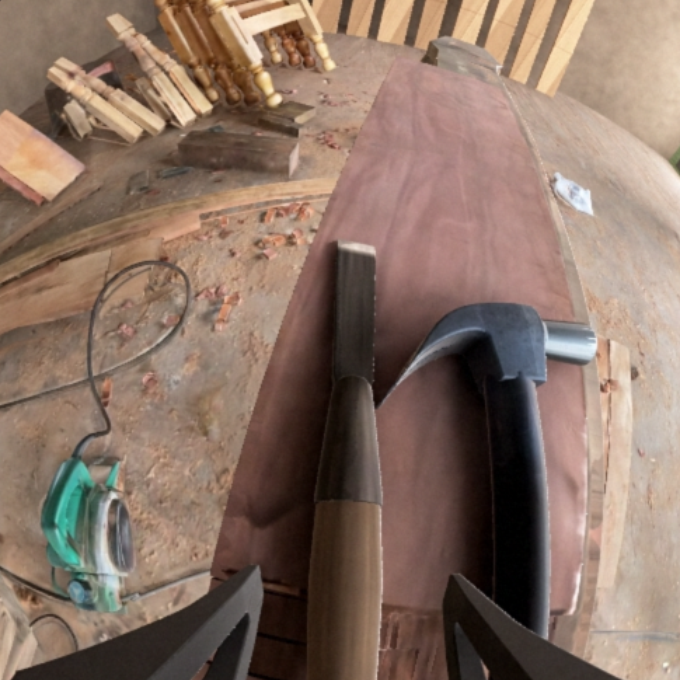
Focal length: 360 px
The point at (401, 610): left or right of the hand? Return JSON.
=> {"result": "right"}
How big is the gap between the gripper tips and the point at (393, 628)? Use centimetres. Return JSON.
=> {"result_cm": 6.3}
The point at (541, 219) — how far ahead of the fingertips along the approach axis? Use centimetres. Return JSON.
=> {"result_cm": 20.3}
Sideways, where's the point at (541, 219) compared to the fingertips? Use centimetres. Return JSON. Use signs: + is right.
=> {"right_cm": 14.8}
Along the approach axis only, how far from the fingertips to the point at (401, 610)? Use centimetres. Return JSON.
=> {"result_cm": 2.6}
